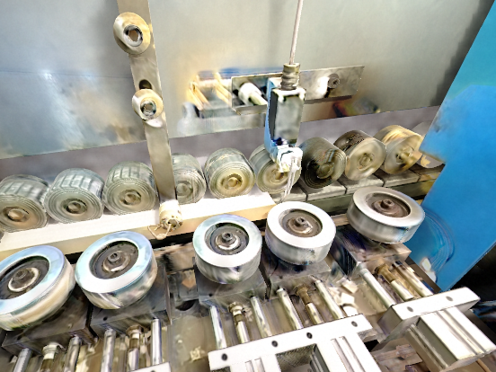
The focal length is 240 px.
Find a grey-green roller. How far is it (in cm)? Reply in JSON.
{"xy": [22, 209], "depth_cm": 26.4}
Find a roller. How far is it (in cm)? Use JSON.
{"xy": [48, 289], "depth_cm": 21.5}
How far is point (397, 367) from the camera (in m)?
0.363
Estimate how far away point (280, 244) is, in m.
0.254
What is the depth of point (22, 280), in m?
0.222
